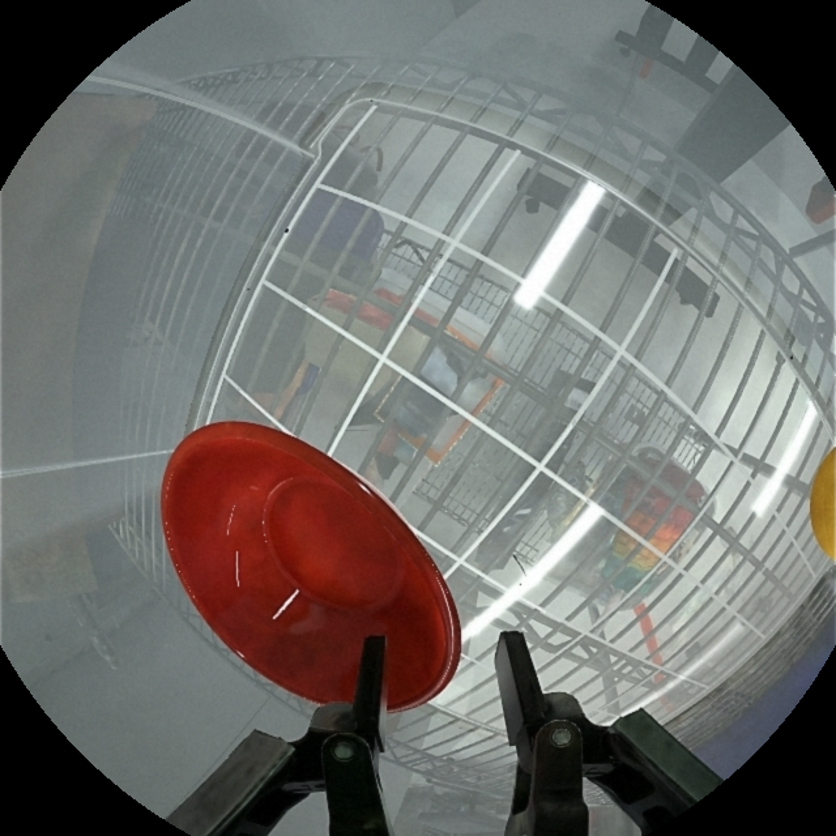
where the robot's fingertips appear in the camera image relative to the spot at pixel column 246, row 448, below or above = below
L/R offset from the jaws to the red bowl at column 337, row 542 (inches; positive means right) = -2.0
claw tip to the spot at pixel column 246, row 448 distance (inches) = 4.5
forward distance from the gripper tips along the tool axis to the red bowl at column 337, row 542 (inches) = 2.6
